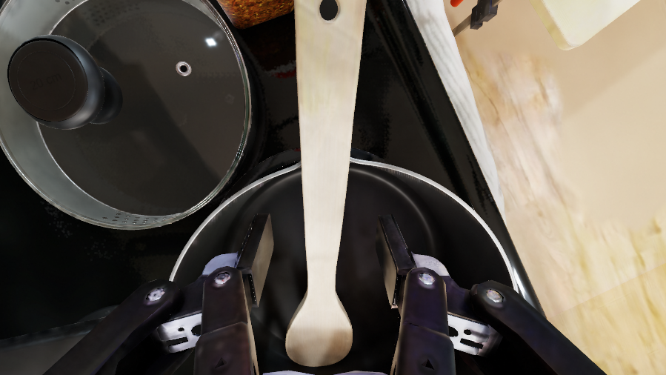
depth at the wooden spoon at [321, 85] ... 3.9 in
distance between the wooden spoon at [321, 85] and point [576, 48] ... 62.6 in
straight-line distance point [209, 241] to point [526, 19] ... 59.5 in
